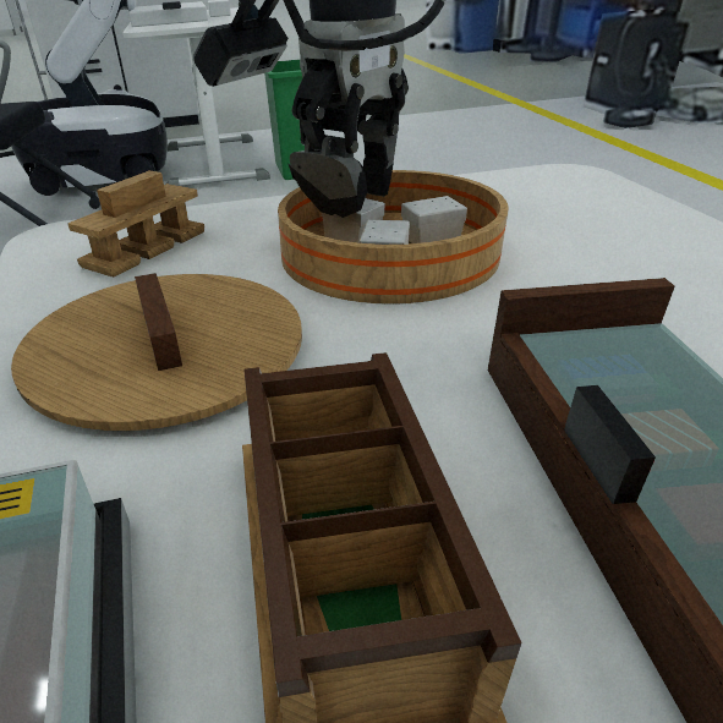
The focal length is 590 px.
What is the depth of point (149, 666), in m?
0.21
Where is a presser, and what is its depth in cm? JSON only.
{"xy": [138, 193], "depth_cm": 47.0}
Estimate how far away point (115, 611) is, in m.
0.21
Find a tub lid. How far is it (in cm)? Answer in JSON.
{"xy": [182, 356], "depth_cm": 34.7}
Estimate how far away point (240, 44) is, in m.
0.43
